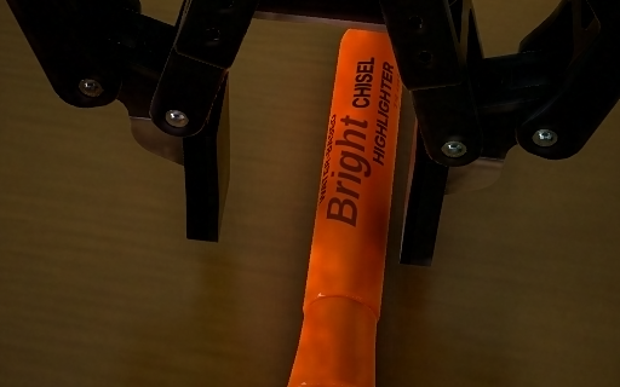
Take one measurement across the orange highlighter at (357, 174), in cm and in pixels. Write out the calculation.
Real span ≈ 1.8 cm
Endpoints: (322, 170), (393, 179)
Span in the image = √((393 - 322)² + (179 - 170)²) = 72 px
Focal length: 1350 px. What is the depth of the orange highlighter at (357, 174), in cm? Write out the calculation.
Distance from the camera = focal length · real span / span in the image = 1350 · 1.8 / 72 = 33.8 cm
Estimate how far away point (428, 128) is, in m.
0.277
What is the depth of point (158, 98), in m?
0.280
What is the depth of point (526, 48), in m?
0.288
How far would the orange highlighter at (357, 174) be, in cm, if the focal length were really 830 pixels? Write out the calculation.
Distance from the camera = focal length · real span / span in the image = 830 · 1.8 / 72 = 20.8 cm
